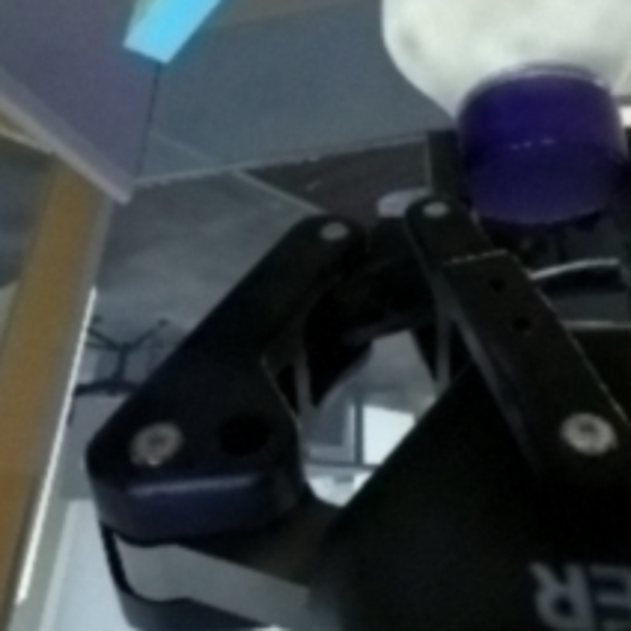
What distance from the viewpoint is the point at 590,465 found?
71 mm

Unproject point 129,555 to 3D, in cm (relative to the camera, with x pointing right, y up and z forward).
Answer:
(-2.0, -2.5, 9.0)

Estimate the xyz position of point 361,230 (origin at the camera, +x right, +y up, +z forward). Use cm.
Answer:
(0.8, 1.5, 11.8)

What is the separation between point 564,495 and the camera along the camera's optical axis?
0.072 meters

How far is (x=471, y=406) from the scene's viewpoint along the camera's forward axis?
0.289ft

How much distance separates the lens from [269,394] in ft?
0.298

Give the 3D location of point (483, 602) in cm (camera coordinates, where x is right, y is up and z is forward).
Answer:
(1.6, -2.5, 7.0)

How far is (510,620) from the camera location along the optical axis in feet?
0.224

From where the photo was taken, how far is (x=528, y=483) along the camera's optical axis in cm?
7.8

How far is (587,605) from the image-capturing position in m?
0.068

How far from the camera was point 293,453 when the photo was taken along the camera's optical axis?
0.278ft

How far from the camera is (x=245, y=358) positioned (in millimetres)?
96
